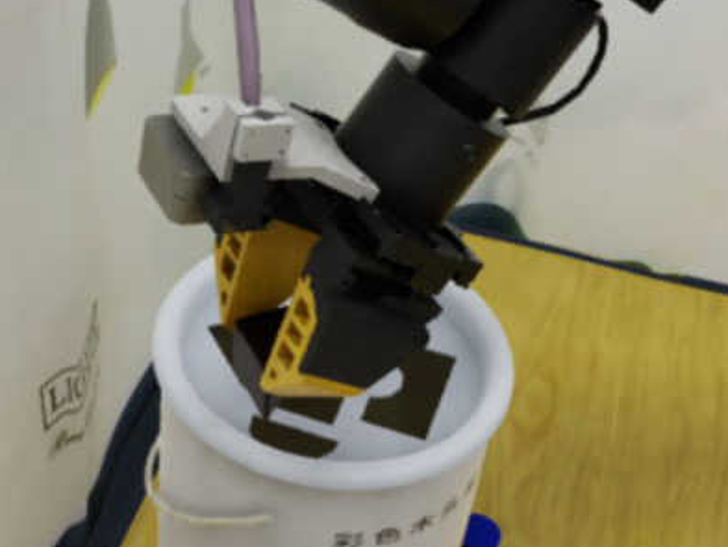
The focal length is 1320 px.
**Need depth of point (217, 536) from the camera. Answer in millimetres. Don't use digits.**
Six hundred forty-five millimetres.

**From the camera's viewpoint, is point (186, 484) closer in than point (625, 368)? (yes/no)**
Yes.

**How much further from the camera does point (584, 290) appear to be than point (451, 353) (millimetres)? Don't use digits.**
Three hundred eighty-four millimetres.

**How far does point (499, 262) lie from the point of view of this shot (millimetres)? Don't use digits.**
One thousand eighty-four millimetres.

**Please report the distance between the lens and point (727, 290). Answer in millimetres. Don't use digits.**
One thousand ninety-five millimetres.

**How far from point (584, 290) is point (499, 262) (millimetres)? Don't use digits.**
Seventy-two millimetres.

